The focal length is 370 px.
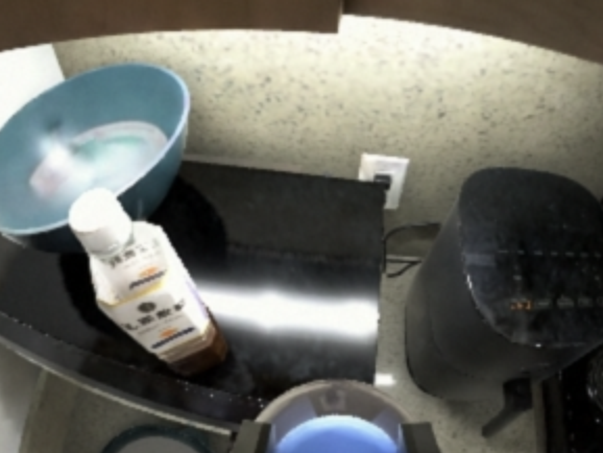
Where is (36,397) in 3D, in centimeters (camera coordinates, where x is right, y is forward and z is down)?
(-44.1, 45.9, 28.9)

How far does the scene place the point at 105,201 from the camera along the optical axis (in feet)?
0.587

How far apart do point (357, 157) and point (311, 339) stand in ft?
0.942

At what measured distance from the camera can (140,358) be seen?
0.341m

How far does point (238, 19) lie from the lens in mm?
97

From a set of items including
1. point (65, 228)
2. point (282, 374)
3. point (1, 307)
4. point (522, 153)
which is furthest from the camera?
point (522, 153)

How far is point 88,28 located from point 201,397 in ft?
1.040

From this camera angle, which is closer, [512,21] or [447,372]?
[512,21]

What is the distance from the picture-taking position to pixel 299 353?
345 mm

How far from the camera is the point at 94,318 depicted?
0.365 meters

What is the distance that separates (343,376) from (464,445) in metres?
0.365

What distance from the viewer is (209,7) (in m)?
0.094

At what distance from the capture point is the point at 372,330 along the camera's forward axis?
356mm

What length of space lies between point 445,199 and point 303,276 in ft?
1.018

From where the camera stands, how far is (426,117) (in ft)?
1.485

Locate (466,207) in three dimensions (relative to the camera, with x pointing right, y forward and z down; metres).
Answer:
(0.202, 0.421, -0.021)

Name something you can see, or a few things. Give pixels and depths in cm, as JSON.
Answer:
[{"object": "blue bowl", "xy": [145, 105], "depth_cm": 47.5}, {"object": "bottle", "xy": [145, 293], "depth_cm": 20.6}, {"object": "black air fryer", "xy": [551, 305], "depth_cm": 34.3}]
